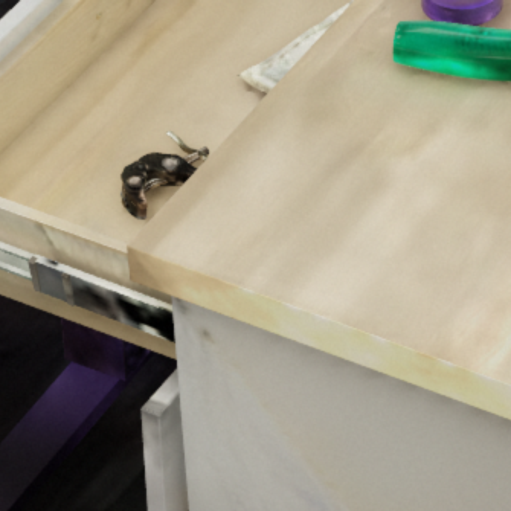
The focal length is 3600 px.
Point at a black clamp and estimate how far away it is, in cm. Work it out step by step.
Position in the image: (177, 173)
Opposite edges: (144, 154), (173, 185)
Size in the image = √((173 − 144)² + (185 − 154)²) = 42 px
True size ≈ 3.8 cm
Distance from the camera = focal length × true size ÷ size in the image = 3600 × 3.8 ÷ 42 = 325.7 cm
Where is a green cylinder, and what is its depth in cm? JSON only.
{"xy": [482, 63], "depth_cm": 300.4}
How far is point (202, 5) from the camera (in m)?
3.369
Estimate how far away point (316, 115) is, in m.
2.997
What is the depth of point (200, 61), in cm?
330.5
